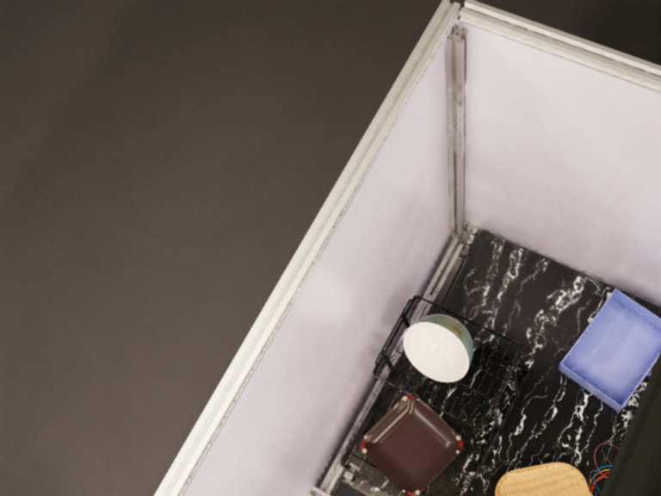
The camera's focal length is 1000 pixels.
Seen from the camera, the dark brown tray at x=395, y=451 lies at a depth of 2.30 m.
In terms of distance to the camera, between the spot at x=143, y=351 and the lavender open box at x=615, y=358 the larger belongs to the spot at x=143, y=351.
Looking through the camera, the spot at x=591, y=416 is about 2.29 m away.
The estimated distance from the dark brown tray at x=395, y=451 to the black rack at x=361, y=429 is 0.09 m.
